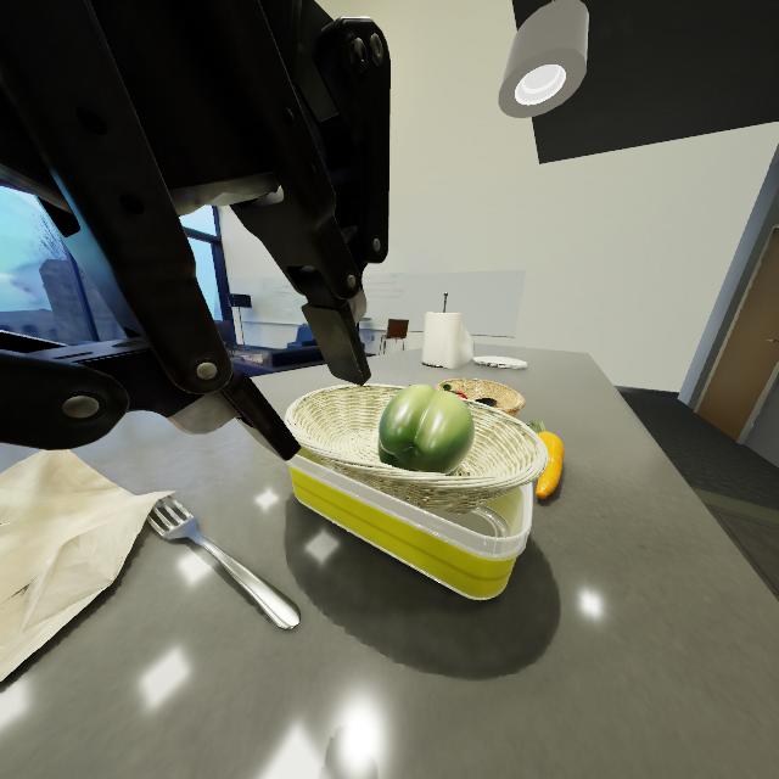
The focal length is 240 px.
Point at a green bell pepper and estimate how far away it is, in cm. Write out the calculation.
Location: (436, 419)
Edge pixels: (379, 422), (474, 432)
Span in pixels = √((474 - 379)² + (432 - 422)²) = 96 px
Physical span ≈ 7.4 cm
Distance from the camera = focal length × physical span / span in pixels = 240 × 7.4 / 96 = 18.5 cm
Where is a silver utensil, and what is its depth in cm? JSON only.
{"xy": [284, 610], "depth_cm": 16.5}
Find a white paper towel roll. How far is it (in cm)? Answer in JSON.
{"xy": [446, 342], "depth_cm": 97.3}
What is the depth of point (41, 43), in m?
0.028
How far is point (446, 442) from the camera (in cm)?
16.6
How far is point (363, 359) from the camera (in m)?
0.104
